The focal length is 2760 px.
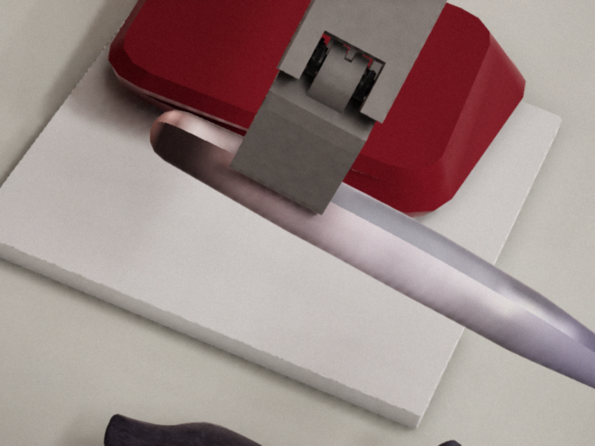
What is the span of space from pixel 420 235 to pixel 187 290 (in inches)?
8.46

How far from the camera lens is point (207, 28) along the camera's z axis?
3.942 ft

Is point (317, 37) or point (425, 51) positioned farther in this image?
point (425, 51)

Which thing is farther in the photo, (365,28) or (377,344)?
(377,344)

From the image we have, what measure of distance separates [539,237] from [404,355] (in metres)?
0.12

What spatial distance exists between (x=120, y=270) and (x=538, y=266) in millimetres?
191

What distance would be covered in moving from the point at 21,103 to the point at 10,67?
0.02 meters

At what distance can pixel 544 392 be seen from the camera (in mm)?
1125

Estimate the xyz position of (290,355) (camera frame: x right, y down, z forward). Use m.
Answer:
(-0.003, 0.052, 1.094)

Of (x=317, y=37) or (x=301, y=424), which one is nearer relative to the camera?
(x=317, y=37)

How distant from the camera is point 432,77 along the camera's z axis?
1.22m

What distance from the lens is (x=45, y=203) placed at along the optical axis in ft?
3.71

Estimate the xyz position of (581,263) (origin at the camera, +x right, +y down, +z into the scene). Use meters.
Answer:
(0.123, 0.017, 1.194)

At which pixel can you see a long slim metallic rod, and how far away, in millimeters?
[371, 222], 910 millimeters

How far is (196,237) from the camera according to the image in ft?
3.72

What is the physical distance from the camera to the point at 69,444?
1.04 metres

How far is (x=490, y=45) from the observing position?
124.3 cm

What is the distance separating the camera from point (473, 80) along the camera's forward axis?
122.0cm
